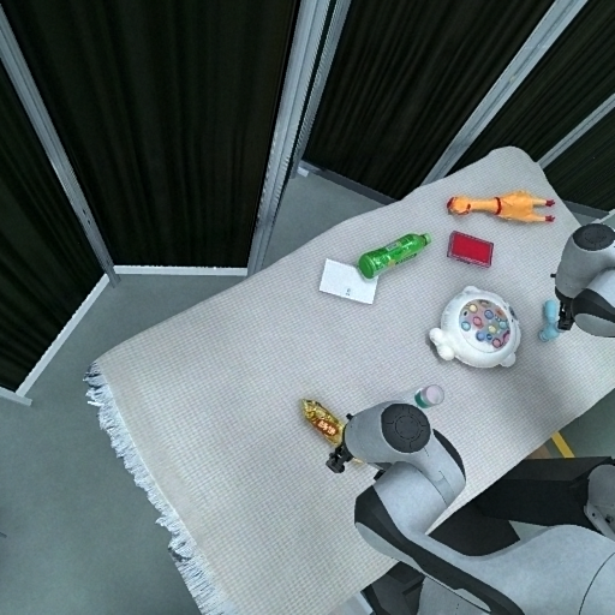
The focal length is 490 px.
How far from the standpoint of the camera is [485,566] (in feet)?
1.84

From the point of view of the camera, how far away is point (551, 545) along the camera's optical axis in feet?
1.75

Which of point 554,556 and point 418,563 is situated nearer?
point 554,556

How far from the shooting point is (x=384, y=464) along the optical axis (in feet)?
2.59

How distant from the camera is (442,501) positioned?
0.69m

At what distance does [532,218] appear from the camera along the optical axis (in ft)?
4.62

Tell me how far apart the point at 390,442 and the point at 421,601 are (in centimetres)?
59.4

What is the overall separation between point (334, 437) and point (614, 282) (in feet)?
2.12

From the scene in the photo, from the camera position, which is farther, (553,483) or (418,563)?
(553,483)

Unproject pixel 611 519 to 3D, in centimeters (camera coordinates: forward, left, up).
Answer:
(113.8, -71.2, -49.6)

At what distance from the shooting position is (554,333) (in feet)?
4.19

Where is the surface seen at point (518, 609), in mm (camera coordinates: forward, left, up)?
(530, -230, -329)

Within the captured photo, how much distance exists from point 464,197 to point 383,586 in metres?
1.07

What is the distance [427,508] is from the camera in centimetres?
67.3

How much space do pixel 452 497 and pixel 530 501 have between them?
0.89 metres

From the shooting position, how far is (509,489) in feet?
4.88

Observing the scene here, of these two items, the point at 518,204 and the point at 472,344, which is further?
the point at 518,204
